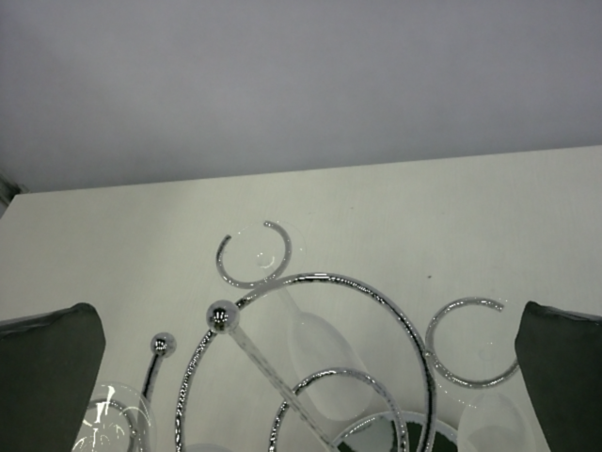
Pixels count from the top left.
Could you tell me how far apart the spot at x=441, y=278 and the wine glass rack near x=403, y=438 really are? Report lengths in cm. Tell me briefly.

About 28.5 cm.

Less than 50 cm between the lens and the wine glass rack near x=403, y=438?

yes

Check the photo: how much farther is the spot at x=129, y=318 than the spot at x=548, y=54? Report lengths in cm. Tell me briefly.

Just about 9.5 cm.

